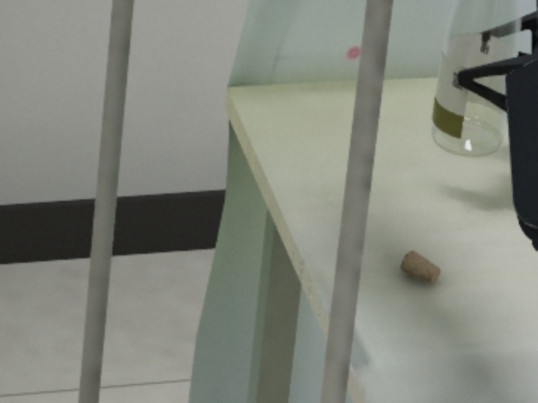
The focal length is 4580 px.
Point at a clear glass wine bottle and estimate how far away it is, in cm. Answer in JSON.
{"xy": [476, 0], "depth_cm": 448.1}
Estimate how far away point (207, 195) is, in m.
5.755
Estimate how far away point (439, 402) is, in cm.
421.5
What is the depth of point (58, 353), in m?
5.547
